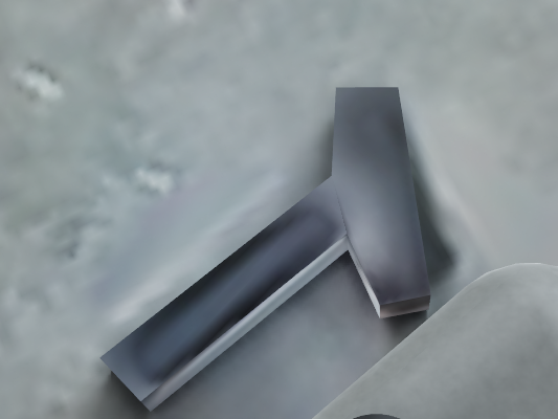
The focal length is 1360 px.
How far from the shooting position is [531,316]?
493mm

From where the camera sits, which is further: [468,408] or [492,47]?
[492,47]

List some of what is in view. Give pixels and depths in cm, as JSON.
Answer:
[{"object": "dark grey t-shaped bracket", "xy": [383, 226], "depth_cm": 68.7}]

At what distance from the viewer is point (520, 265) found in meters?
0.52

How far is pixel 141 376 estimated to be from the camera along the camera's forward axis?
672 millimetres

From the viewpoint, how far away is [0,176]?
2.438ft

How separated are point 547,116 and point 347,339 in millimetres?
163

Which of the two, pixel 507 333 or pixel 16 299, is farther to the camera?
pixel 16 299

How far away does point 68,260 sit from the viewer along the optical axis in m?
0.73

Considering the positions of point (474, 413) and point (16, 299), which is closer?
point (474, 413)

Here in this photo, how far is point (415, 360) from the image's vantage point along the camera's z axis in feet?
1.64

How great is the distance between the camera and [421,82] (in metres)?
0.74

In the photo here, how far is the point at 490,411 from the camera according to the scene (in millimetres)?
482

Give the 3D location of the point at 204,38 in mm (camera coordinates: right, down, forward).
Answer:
(-42, -96, 760)

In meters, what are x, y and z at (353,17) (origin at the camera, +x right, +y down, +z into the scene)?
(0.041, -0.107, 0.758)

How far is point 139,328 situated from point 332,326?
0.10 m

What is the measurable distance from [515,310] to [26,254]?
12.65 inches

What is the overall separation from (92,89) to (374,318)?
0.667 ft
